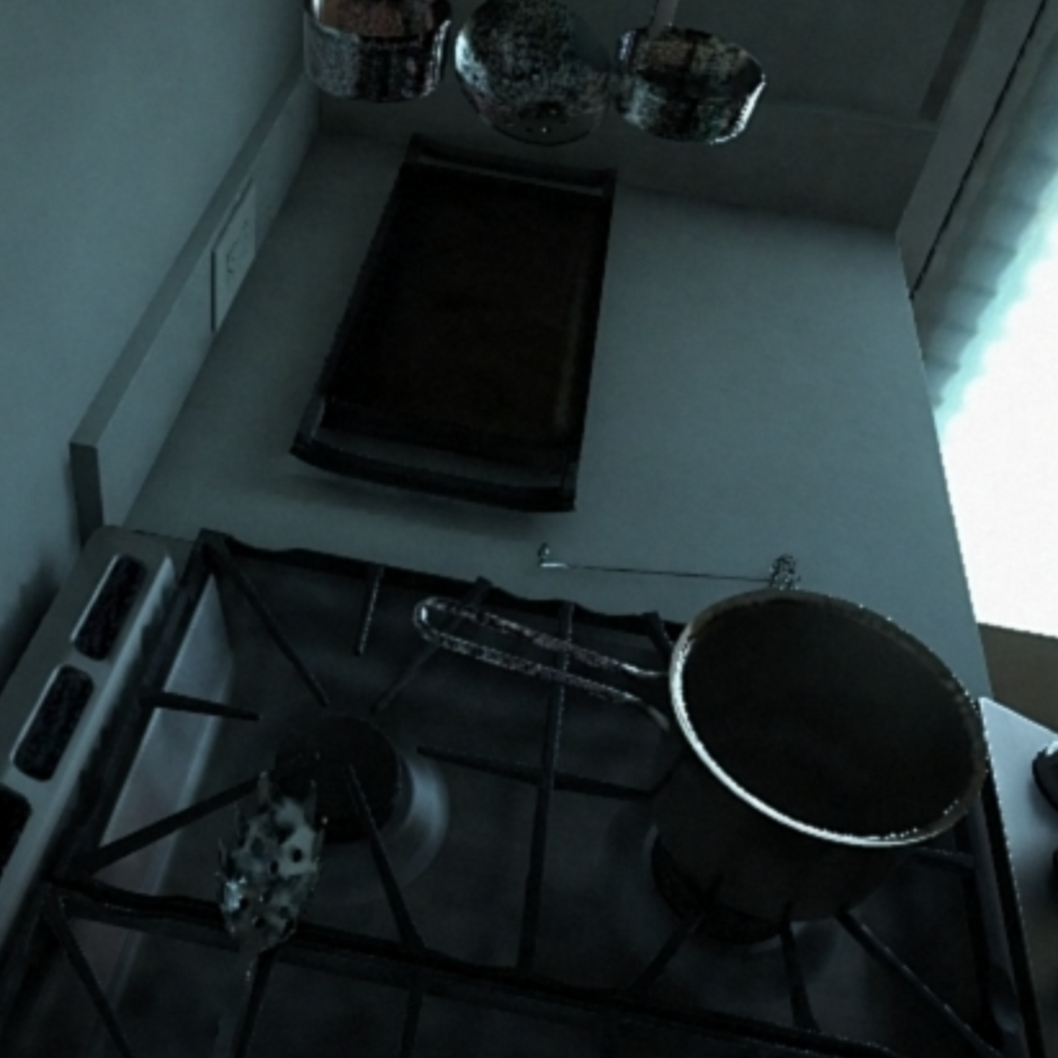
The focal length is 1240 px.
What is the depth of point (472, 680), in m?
0.855
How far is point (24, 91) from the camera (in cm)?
63.6
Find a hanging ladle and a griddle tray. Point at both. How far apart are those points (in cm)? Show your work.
Hanging ladle: pixel (379, 39), depth ≈ 53.6 cm
Griddle tray: pixel (498, 335), depth ≈ 107.0 cm
Difference in the image plane ≈ 10.3 cm
Depth difference = 107.0 - 53.6 = 53.4 cm
Total distance = √(difference in the image plane² + depth difference²) = √(10.3² + 53.4²) = 54.4 cm
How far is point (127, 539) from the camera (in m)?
0.809
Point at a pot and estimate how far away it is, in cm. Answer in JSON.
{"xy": [812, 740], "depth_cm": 75.2}
